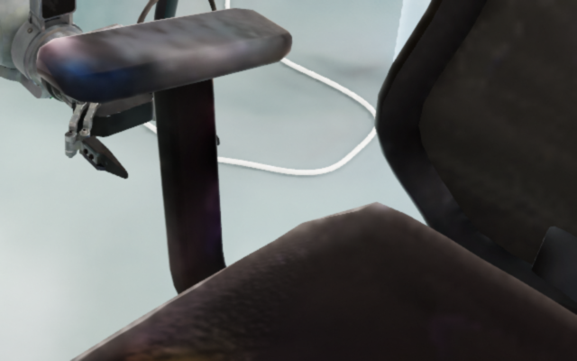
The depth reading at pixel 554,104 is 4.1 feet.
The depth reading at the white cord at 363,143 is 7.4 feet.
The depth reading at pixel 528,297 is 4.1 feet.
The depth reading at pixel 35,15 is 4.5 feet.
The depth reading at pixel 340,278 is 4.0 feet.
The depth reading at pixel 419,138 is 4.5 feet.
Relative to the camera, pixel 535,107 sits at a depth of 4.2 feet.
